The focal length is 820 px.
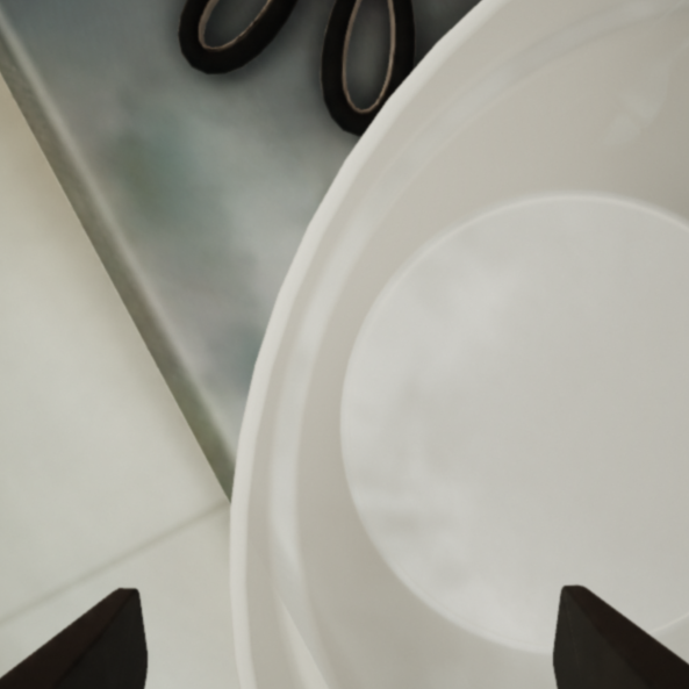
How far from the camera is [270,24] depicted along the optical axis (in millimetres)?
361

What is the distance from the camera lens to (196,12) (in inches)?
14.21

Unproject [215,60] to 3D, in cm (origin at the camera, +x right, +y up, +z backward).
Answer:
(-5.6, 12.4, -36.0)

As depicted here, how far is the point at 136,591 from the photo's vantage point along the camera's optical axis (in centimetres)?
11.1

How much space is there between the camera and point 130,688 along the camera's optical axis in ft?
0.35

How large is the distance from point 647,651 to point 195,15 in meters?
0.34

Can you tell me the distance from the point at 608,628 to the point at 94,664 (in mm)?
59

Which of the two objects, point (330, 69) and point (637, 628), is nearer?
point (637, 628)

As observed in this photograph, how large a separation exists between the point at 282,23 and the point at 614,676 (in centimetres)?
33.2

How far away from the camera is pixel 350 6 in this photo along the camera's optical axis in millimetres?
362

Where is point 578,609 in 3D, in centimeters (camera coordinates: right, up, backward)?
(3.0, -3.4, -10.4)

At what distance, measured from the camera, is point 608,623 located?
0.318ft

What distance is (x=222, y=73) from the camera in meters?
0.37

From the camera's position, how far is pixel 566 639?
11.0cm

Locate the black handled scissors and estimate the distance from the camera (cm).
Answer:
(399,40), 36.2 cm

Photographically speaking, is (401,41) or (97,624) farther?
(401,41)
